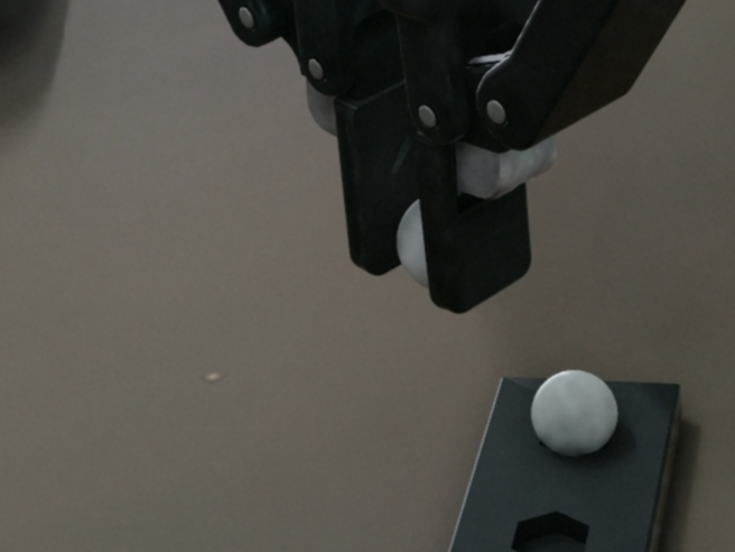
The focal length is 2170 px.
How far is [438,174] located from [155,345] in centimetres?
20.6

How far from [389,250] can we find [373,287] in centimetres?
17.1

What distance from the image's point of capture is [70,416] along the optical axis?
556mm

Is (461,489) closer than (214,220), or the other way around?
(461,489)

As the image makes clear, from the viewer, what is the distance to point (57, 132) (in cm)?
69.2

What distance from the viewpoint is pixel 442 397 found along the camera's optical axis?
1.785 feet

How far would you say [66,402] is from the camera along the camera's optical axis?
561 millimetres

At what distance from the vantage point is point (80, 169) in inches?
26.35

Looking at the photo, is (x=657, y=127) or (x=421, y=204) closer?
(x=421, y=204)

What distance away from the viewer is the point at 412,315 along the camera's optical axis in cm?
57.8

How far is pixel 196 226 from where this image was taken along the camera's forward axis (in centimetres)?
63.1

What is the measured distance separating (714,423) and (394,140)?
5.87 inches

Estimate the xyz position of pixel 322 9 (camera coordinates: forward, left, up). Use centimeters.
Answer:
(39.0, 0.8, 4.8)

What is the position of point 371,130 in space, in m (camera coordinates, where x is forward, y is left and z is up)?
(0.406, -0.001, 0.027)

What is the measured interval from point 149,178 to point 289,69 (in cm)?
7.7

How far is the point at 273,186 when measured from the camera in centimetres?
64.6

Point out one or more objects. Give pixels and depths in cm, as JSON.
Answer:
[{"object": "white ball", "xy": [584, 406], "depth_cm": 49.4}]
